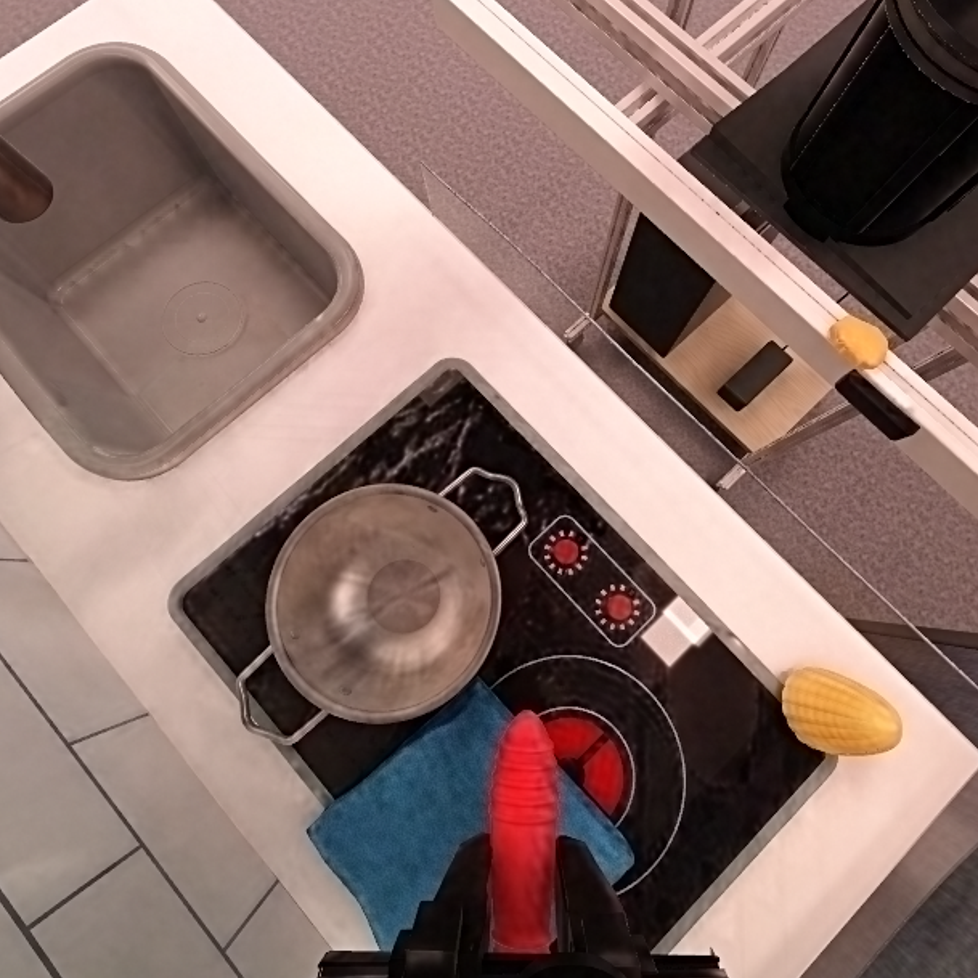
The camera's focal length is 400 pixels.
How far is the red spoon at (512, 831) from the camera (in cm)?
13.1
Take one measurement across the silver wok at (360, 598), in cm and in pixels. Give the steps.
Physical size ~ 9.7 cm
Edge pixels: (271, 570), (492, 641)
Apparent size = sqrt((492 - 271)**2 + (641 - 570)**2) = 232 px
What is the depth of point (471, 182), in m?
0.965
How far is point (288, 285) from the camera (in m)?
0.293
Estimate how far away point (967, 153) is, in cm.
17.2
